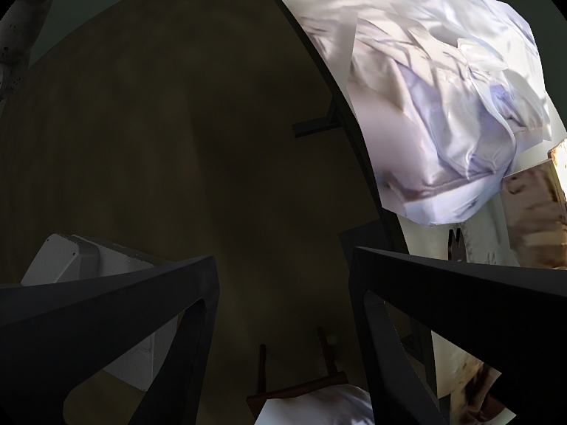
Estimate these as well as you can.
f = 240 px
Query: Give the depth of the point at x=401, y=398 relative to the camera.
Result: 3.5 cm
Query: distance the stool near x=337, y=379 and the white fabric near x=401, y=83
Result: 59.6 cm
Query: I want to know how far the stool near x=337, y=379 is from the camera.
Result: 46.0 cm
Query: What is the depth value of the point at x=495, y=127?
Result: 15.7 cm
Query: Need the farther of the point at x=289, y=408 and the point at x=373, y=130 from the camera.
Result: the point at x=289, y=408
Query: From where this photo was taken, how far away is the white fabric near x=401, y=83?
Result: 17.8 cm
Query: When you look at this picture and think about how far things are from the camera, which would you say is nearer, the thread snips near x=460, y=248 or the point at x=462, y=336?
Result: the point at x=462, y=336
